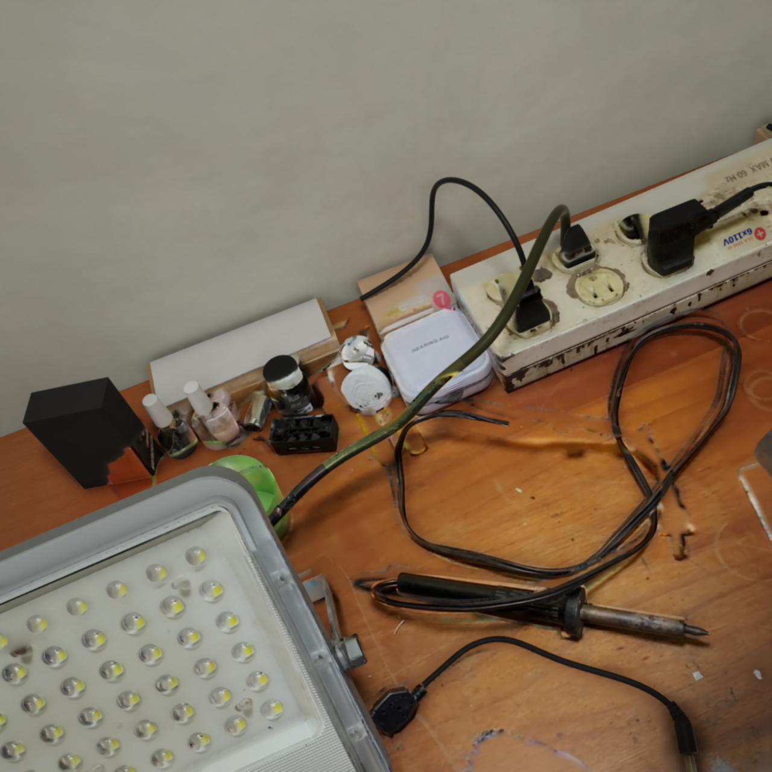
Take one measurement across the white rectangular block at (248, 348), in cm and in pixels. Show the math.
True size ≈ 14.8 cm
Opposite edges: (154, 386), (324, 318)
Size in pixels = √((324 − 154)² + (386 − 318)²) = 183 px
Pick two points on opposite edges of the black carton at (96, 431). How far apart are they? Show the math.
True size ≈ 6.7 cm
Opposite edges: (58, 460), (130, 406)
Size in pixels = √((130 − 58)² + (460 − 406)²) = 90 px
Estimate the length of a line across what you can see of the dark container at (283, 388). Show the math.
True size ≈ 3.2 cm
Opposite edges: (270, 396), (307, 377)
Size in pixels = √((307 − 270)² + (396 − 377)²) = 42 px
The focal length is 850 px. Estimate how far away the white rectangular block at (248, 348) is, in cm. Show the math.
Depth = focal length × true size ÷ size in pixels = 850 × 14.8 ÷ 183 = 68.7 cm
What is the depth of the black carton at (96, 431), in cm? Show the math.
Depth = focal length × true size ÷ size in pixels = 850 × 6.7 ÷ 90 = 63.3 cm
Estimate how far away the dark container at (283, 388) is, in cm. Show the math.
Depth = focal length × true size ÷ size in pixels = 850 × 3.2 ÷ 42 = 64.8 cm
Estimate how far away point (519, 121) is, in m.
0.648
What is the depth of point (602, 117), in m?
0.670
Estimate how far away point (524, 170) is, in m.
0.684
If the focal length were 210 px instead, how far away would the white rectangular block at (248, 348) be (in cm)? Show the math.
Depth = focal length × true size ÷ size in pixels = 210 × 14.8 ÷ 183 = 17.0 cm
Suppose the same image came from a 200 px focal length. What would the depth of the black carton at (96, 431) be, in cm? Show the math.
Depth = focal length × true size ÷ size in pixels = 200 × 6.7 ÷ 90 = 14.9 cm
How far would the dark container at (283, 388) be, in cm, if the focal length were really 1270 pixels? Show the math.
Depth = focal length × true size ÷ size in pixels = 1270 × 3.2 ÷ 42 = 96.8 cm
